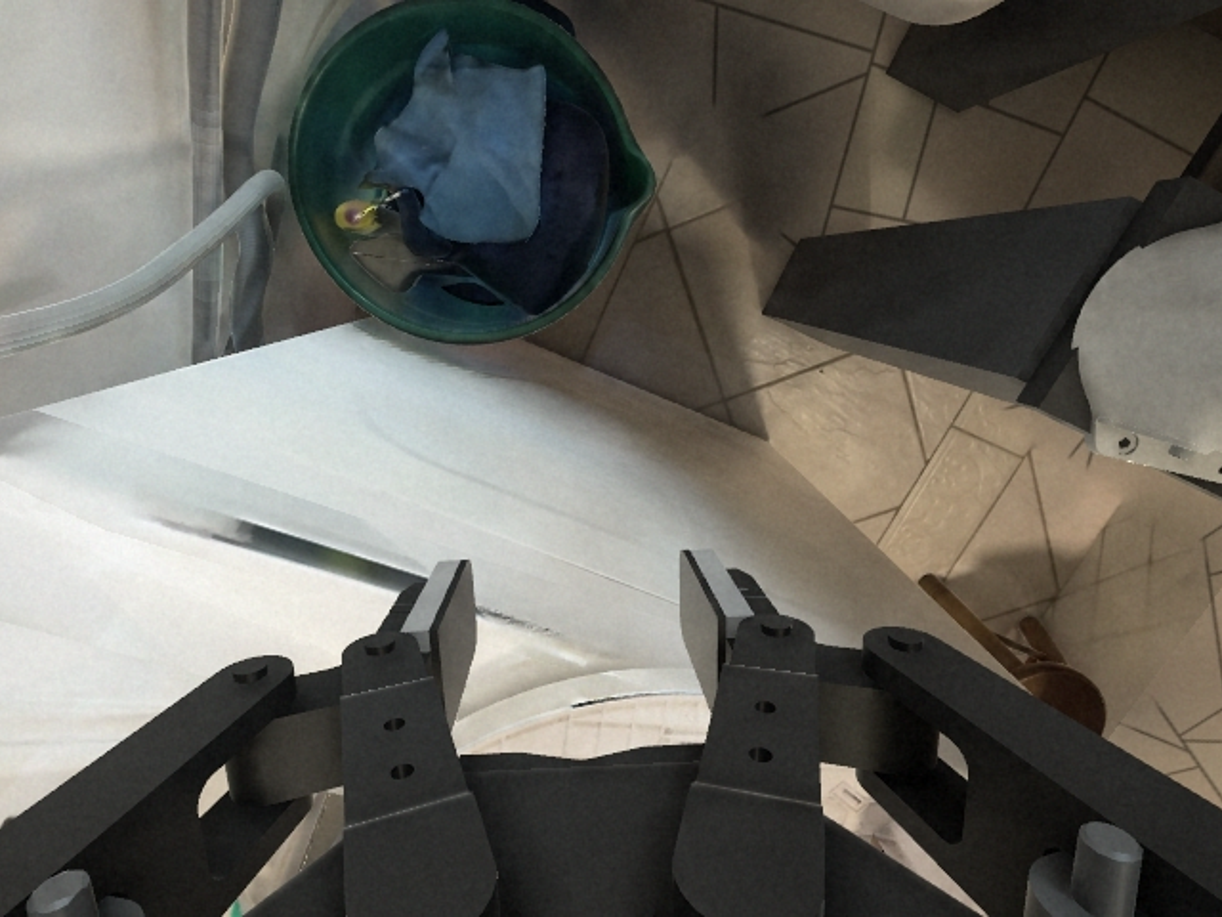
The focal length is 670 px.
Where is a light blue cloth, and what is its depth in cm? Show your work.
Pixel: (459, 169)
Opposite edges: (435, 233), (501, 64)
Size in pixels = sqrt((501 - 435)^2 + (233 - 64)^2) = 181 px
True size ≈ 18.4 cm
Distance = focal length * true size / size in pixels = 670 * 18.4 / 181 = 68.1 cm
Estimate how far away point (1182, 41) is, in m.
1.082
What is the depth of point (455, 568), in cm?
14.4
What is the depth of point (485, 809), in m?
0.074
